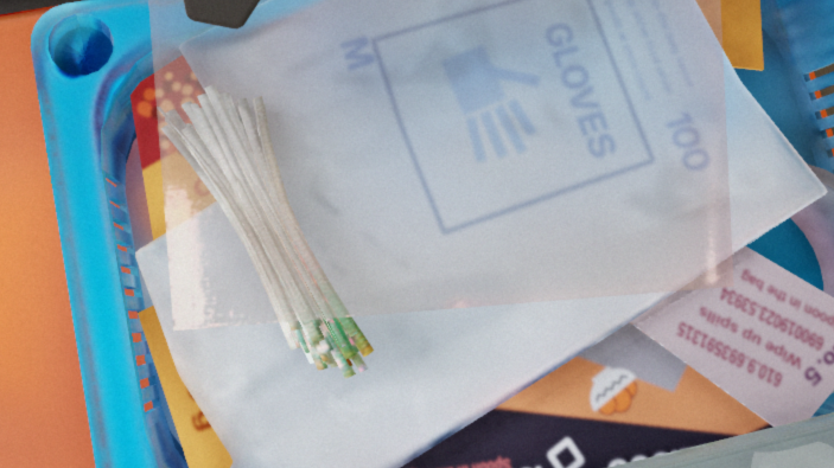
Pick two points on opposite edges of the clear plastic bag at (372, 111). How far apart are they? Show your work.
Physical size ≈ 14.9 cm
Opposite edges: (157, 129), (724, 84)
Apparent size = √((724 - 157)² + (129 - 84)²) = 569 px
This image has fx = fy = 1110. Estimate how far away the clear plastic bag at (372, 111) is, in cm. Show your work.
Depth = focal length · physical size / apparent size = 1110 · 14.9 / 569 = 29.1 cm
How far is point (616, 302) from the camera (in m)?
0.37
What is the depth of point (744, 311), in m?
0.38
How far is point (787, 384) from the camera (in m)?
0.37
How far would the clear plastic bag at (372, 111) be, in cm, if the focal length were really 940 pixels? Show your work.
Depth = focal length · physical size / apparent size = 940 · 14.9 / 569 = 24.6 cm
